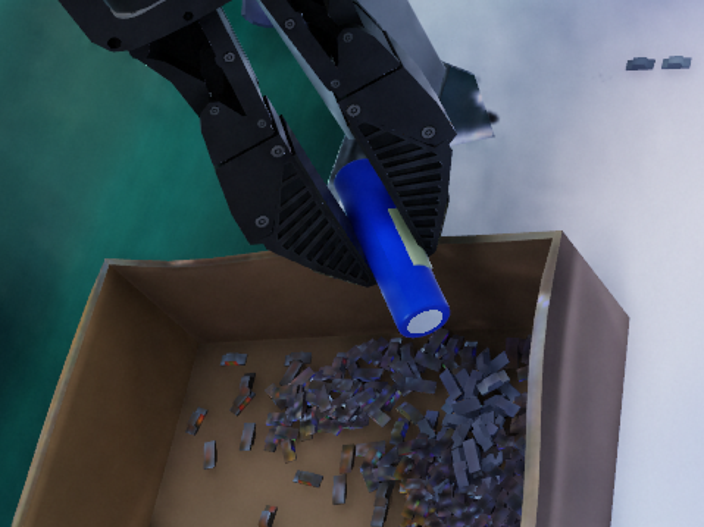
What's the depth of the point at (144,247) in this frame? Give it in cm.
It's roughly 74.0 cm from the lens.
Report the point-to-point distance between the point at (144,247) and the point at (66,476). Give it in cm.
Approximately 18.9 cm.
Who is nearer to the camera, the point at (168,454) or the point at (282,165)?
The nearer one is the point at (282,165).
How far from the camera would you say the point at (319,110) is? Give it in cm.
The point at (319,110) sits about 74.3 cm away.
What's the distance to the point at (579,140) from the camera position? Give it in cm.
Looks like 65.2 cm.
Distance of the point at (493,347) from the lens? Give it in cm.
About 60.6 cm.
